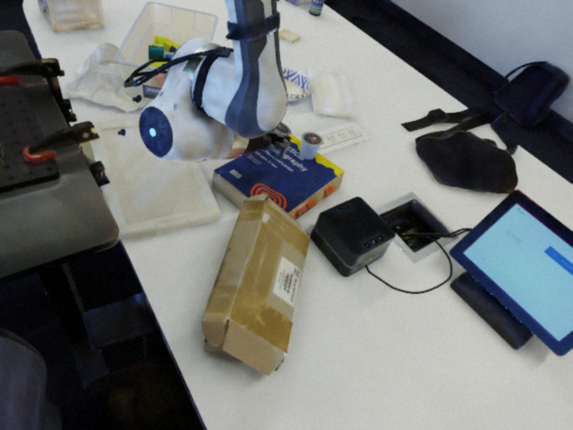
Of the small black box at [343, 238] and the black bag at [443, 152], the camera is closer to the small black box.
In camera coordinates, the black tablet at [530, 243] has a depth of 743 mm.
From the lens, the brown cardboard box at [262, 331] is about 592 mm away.
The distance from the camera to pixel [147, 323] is 776 mm.
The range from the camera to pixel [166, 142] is 544 mm.
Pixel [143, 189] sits 815 mm from the camera.
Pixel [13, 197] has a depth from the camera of 576 mm.
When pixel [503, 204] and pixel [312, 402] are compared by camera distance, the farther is pixel [503, 204].
